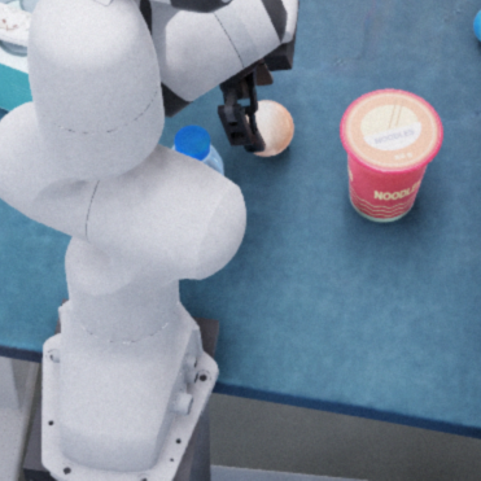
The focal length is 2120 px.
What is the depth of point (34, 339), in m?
2.28
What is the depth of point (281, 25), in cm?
208.4
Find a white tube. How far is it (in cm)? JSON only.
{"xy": [5, 26], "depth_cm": 237.7}
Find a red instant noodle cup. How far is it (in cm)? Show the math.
Location: (402, 132)
Opposite edges: (339, 132), (424, 172)
Span in the image = √((424 - 339)² + (172 - 132)²) = 94 px
True span ≈ 10.3 cm
Depth = focal length × true span / span in the image = 2120 × 10.3 / 94 = 232.3 cm
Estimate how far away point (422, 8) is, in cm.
252.6
